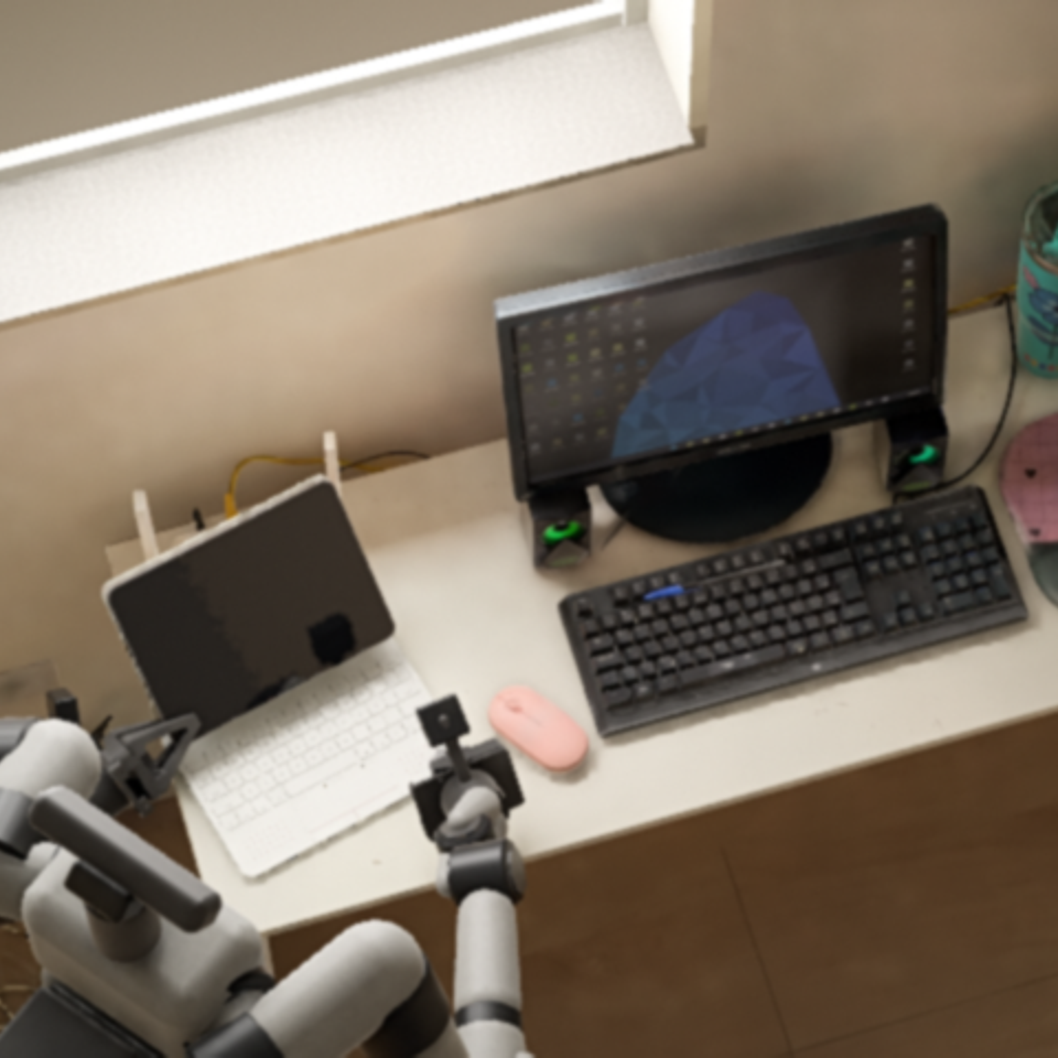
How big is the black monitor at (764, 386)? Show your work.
True span: about 45.3 cm
Edge pixels: (507, 444), (947, 346)
Span in pixels = sqrt((947 - 507)^2 + (444 - 346)^2) = 451 px
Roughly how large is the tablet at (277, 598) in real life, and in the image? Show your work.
True span: about 25.1 cm
Edge pixels: (139, 670), (365, 554)
Span in pixels = sqrt((365 - 139)^2 + (670 - 554)^2) = 254 px
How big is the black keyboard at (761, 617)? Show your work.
True span: about 45.1 cm
Edge pixels: (577, 669), (1004, 549)
Span in pixels = sqrt((1004 - 577)^2 + (669 - 549)^2) = 444 px
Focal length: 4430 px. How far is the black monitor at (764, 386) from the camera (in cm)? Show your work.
Depth = focal length * true span / span in pixels = 4430 * 45.3 / 451 = 445.0 cm
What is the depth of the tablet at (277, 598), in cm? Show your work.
Depth = focal length * true span / span in pixels = 4430 * 25.1 / 254 = 437.8 cm
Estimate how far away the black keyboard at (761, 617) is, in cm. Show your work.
Depth = focal length * true span / span in pixels = 4430 * 45.1 / 444 = 450.0 cm
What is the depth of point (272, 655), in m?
4.372
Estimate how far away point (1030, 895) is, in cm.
519.5
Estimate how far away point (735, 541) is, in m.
4.524
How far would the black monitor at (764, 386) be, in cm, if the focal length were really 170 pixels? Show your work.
Depth = focal length * true span / span in pixels = 170 * 45.3 / 451 = 17.1 cm
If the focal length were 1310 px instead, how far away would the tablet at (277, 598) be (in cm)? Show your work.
Depth = focal length * true span / span in pixels = 1310 * 25.1 / 254 = 129.5 cm
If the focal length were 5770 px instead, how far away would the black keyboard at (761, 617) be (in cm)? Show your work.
Depth = focal length * true span / span in pixels = 5770 * 45.1 / 444 = 586.1 cm
